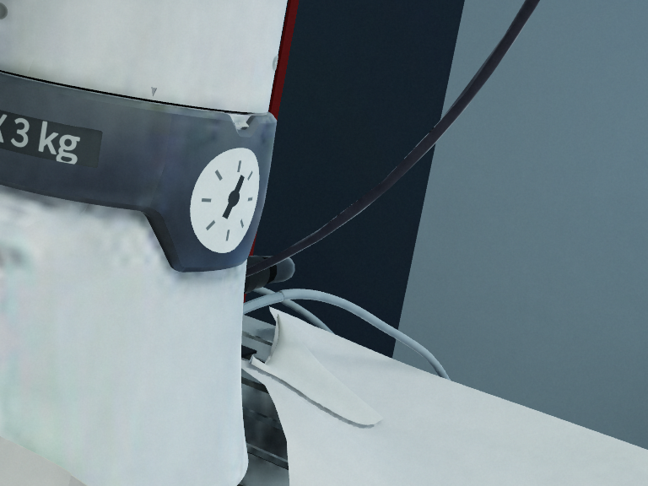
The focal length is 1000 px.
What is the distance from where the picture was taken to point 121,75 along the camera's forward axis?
0.316 m

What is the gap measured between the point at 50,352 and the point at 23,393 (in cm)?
1.6

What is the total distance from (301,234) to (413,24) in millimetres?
306

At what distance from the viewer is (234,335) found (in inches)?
14.71

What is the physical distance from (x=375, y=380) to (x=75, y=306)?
13.40 inches

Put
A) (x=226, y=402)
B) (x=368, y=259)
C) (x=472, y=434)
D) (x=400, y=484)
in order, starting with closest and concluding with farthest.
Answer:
(x=226, y=402) < (x=400, y=484) < (x=472, y=434) < (x=368, y=259)

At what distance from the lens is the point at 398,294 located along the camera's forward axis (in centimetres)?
137.4

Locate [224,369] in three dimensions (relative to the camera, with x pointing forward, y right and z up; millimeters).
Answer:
(367, -37, -47)

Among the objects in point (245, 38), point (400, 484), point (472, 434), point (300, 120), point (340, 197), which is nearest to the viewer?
point (245, 38)

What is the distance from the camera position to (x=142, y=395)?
1.105ft

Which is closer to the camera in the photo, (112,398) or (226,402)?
(112,398)

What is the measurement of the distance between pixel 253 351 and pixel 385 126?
0.613 metres

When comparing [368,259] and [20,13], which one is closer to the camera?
[20,13]

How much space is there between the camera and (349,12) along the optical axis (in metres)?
1.082

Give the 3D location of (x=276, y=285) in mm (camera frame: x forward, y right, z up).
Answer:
(1095, -52, -47)

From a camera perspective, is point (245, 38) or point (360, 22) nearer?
point (245, 38)

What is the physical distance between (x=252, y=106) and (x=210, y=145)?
27 millimetres

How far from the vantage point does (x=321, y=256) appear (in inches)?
45.87

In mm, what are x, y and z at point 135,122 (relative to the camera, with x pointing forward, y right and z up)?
(316, -60, 38)

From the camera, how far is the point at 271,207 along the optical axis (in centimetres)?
104.7

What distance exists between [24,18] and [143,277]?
91 millimetres

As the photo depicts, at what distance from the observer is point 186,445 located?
35.0 centimetres

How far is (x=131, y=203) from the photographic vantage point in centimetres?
32.1
